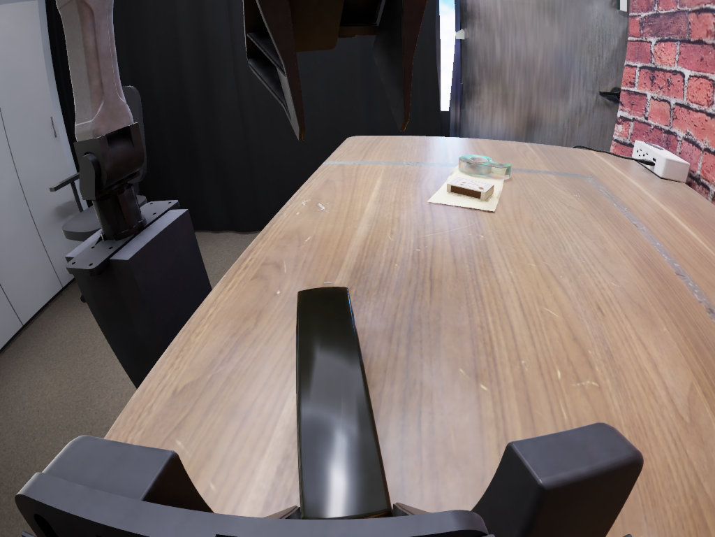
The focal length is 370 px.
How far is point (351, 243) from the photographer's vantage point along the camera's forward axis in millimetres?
362

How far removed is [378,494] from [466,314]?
0.180m

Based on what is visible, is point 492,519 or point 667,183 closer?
point 492,519

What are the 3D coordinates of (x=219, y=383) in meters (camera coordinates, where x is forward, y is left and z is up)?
(0.218, 0.089, -0.074)

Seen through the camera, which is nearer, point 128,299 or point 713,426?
point 713,426

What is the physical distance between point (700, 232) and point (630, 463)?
54.7 cm

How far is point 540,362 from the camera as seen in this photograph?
0.706 ft

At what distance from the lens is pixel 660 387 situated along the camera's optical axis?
7.01 inches

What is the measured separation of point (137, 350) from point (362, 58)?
5.600 feet

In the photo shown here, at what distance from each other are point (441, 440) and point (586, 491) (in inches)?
6.07

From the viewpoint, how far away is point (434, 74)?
165.0 cm

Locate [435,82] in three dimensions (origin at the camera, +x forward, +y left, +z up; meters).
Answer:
(1.673, -0.396, 0.942)

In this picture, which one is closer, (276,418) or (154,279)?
(276,418)

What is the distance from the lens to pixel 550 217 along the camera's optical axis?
39.5 centimetres

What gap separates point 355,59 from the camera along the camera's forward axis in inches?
65.04

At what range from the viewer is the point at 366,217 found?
41.2cm

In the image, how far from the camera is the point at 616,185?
0.491 m
